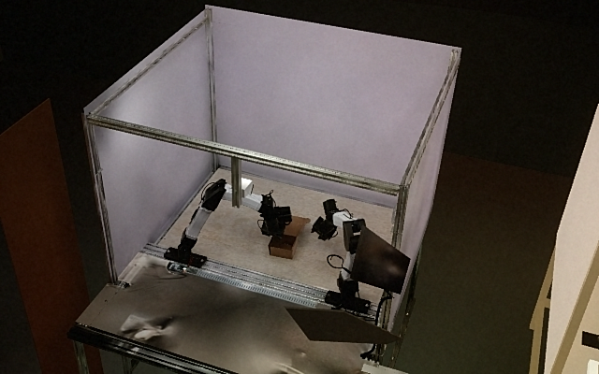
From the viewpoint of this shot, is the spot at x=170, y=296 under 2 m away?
no

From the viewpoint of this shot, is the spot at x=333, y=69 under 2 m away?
no

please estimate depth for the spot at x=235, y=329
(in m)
3.05 m

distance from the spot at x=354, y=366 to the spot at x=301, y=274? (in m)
0.58 m

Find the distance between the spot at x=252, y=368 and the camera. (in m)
2.89 m

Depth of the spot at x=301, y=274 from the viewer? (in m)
3.35 m

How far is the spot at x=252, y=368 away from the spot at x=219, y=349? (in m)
0.17 m

